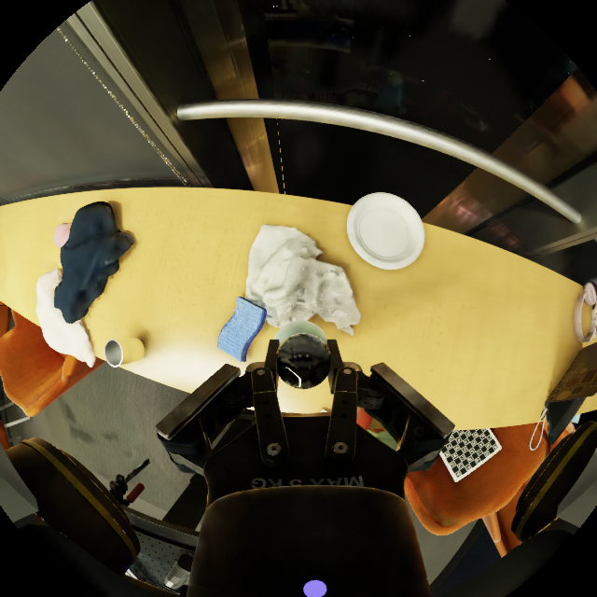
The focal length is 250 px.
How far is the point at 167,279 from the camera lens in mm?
497

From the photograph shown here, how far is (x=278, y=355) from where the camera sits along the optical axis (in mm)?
159

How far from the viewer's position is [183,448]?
0.087 meters

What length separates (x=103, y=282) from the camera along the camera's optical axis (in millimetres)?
485

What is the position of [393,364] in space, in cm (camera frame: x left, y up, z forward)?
(-19.1, -13.2, 46.8)

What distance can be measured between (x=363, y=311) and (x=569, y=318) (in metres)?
0.734

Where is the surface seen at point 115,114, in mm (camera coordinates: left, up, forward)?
(350, 352, 292)

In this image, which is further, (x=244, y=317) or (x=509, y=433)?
(x=509, y=433)

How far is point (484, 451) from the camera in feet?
1.745

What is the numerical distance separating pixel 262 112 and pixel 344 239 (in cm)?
29.4

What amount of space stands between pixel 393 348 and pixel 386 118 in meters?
0.431

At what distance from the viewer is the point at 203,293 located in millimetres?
492

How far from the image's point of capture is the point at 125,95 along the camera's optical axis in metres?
0.251

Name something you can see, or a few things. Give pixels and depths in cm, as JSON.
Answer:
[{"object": "cream cloth", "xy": [76, 334], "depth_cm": 47.2}, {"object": "white crumpled cloth", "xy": [283, 248], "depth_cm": 46.7}, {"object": "white plate", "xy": [381, 243], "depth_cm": 48.8}, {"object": "navy cloth", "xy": [85, 249], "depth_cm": 43.6}, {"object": "pink headphones", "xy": [577, 321], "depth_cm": 43.0}]

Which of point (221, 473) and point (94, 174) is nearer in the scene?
point (221, 473)

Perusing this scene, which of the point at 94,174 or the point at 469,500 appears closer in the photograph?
the point at 469,500

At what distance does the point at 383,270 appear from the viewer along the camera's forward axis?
1.591ft

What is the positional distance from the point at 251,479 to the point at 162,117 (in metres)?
0.523
